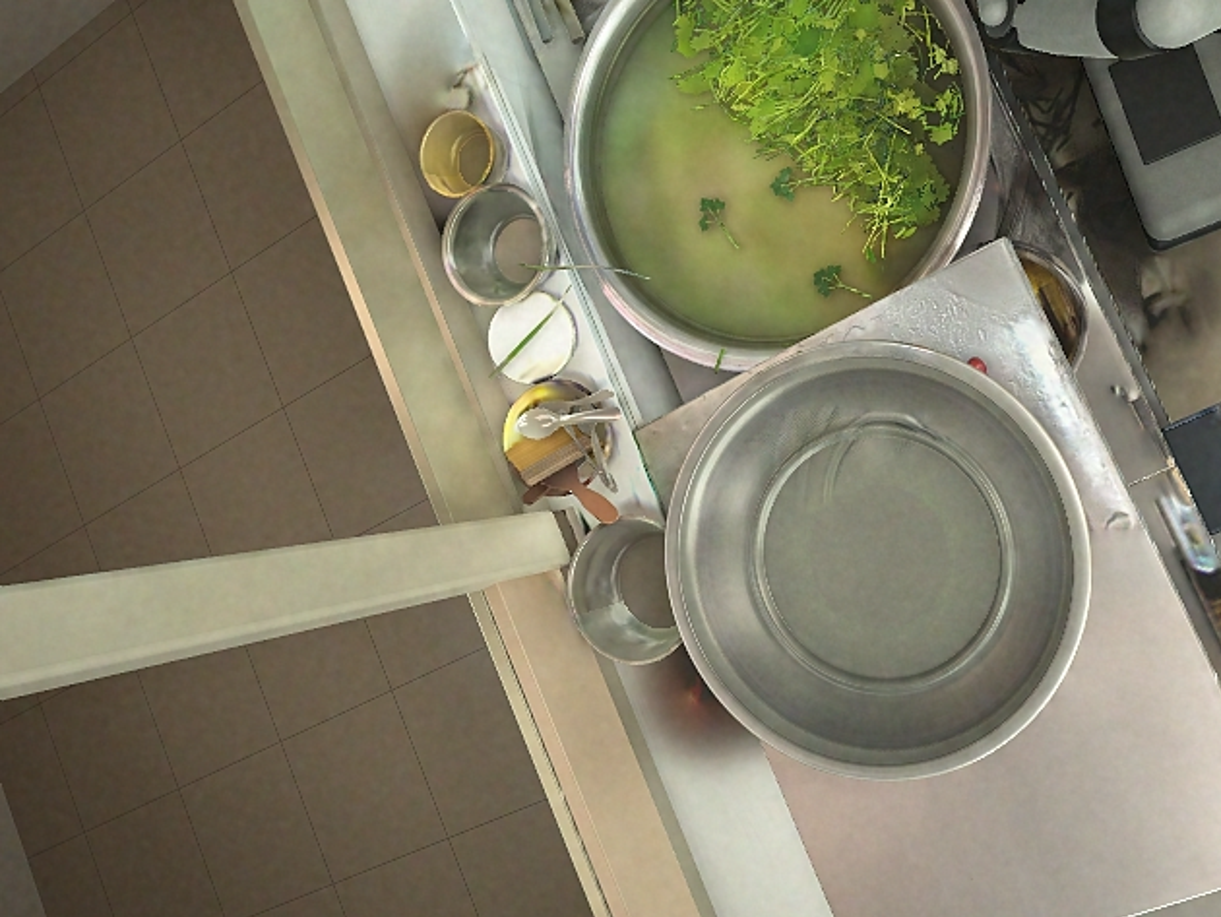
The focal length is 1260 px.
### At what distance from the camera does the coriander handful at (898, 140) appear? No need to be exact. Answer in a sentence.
It's about 1.8 m away.

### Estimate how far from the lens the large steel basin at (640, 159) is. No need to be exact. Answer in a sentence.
Its depth is about 1.9 m.

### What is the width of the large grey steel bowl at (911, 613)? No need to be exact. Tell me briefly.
0.5 m

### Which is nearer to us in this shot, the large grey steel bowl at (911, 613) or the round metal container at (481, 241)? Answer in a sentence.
Pretty sure it's the large grey steel bowl.

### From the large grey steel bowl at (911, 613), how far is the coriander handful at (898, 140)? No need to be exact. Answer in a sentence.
My estimate is 0.7 m.

